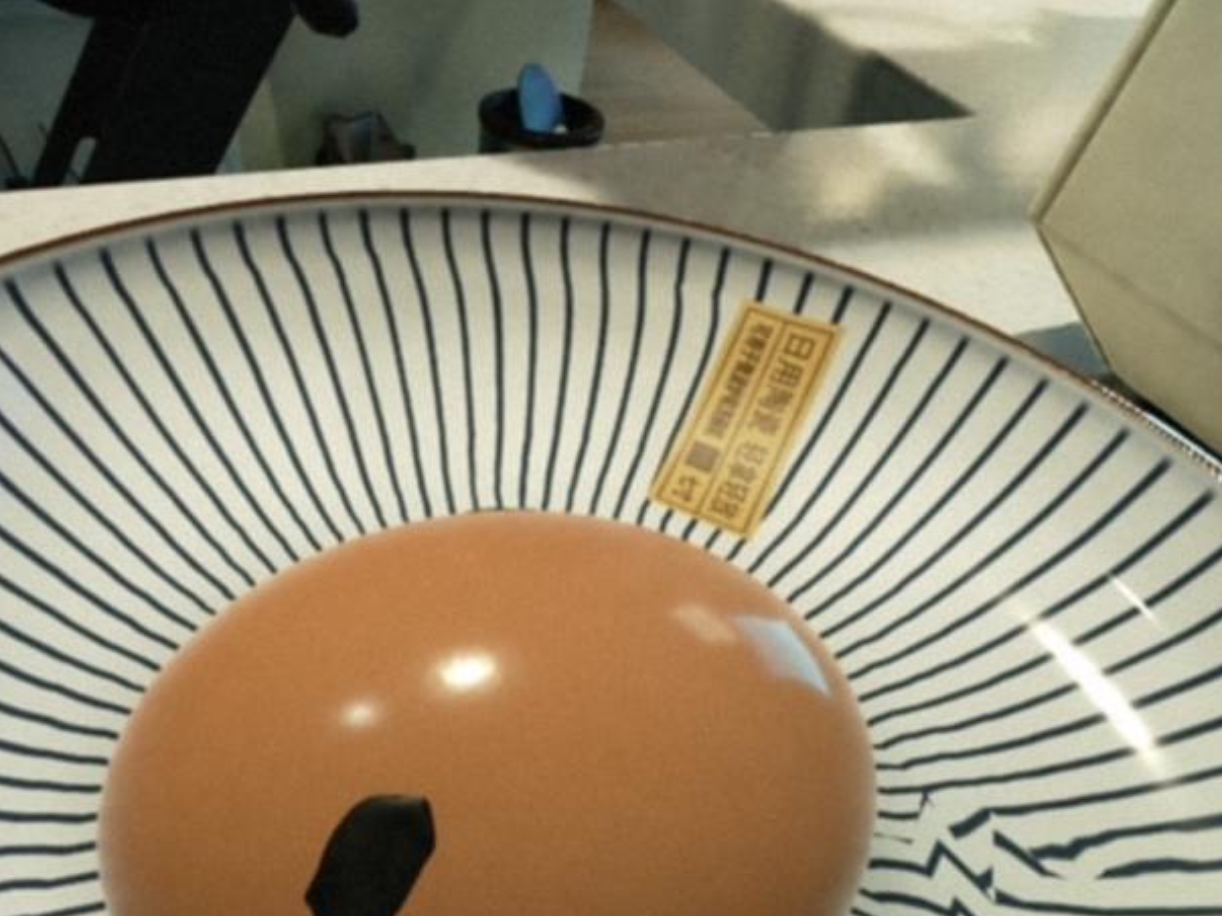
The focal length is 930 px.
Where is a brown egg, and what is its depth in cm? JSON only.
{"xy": [552, 904], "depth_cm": 5.0}
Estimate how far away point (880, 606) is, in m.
0.121
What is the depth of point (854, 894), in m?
0.064
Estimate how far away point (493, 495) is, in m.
0.127
